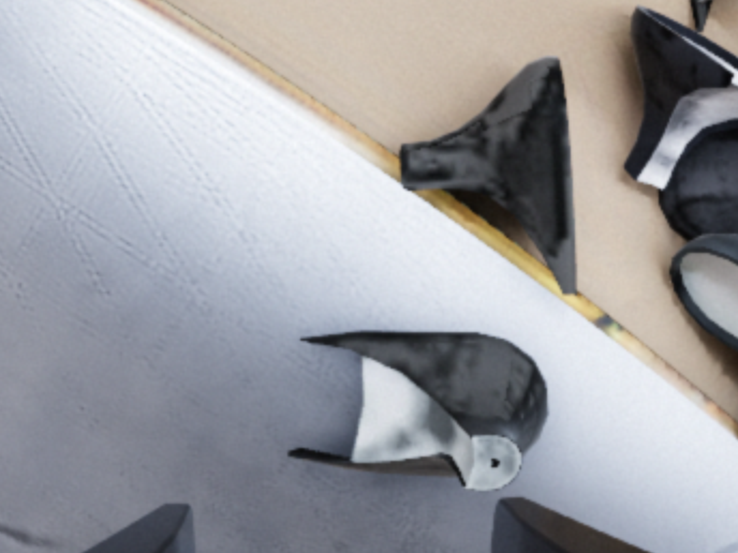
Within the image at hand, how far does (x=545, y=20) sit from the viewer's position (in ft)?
0.70

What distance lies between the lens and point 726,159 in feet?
0.67

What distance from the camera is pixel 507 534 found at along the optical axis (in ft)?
0.33

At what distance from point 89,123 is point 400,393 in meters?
0.12

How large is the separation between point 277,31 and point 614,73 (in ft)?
0.35

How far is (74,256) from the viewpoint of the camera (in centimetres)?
19.6

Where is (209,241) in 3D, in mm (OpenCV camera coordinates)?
(-45, -10, 199)

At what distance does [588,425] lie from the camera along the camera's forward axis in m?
0.22

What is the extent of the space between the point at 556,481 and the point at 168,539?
0.539ft

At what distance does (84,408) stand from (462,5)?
0.17 metres

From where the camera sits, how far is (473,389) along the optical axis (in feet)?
0.63

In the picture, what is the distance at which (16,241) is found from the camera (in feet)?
0.63

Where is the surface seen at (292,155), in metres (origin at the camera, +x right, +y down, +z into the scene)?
(-0.021, -0.034, 0.199)

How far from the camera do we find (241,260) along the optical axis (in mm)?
201

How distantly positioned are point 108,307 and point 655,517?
0.630 ft

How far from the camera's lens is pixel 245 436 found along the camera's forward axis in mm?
208

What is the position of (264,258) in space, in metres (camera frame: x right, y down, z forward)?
(-0.029, -0.005, 0.202)
